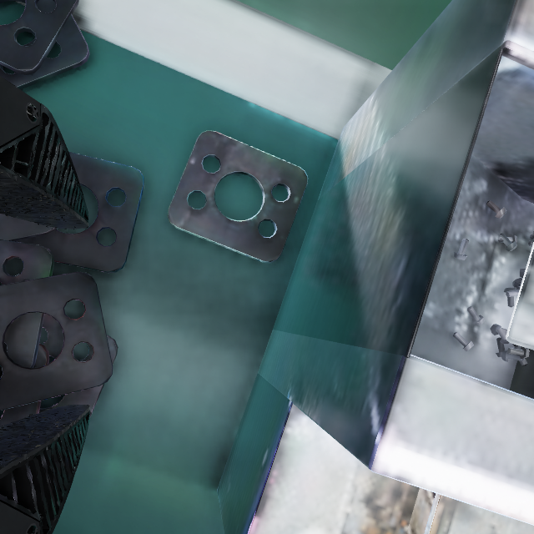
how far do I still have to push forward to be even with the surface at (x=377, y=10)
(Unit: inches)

3.1 in

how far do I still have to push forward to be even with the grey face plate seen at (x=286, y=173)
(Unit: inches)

2.3 in

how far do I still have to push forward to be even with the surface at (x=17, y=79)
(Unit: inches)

0.9 in

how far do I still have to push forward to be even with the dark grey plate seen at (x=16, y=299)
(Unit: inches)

0.6 in

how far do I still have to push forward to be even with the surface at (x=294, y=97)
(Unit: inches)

2.5 in

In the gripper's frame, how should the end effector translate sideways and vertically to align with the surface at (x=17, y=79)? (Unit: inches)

1.8 in left and 4.2 in up

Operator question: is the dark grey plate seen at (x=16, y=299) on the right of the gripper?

nope

